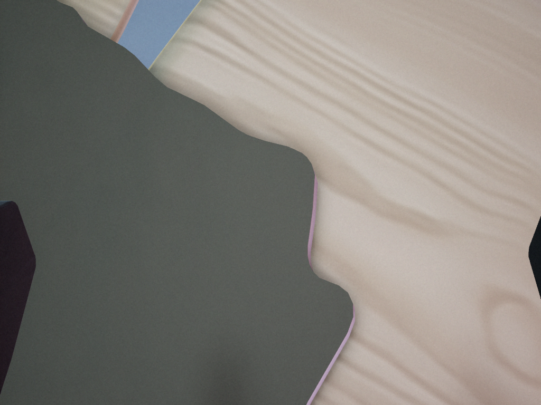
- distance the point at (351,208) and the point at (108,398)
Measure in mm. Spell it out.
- one hundred twenty-three millimetres
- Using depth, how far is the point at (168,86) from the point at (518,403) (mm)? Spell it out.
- two hundred one millimetres
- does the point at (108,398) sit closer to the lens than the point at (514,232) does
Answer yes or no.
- yes
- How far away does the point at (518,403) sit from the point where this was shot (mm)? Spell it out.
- two hundred twenty-one millimetres
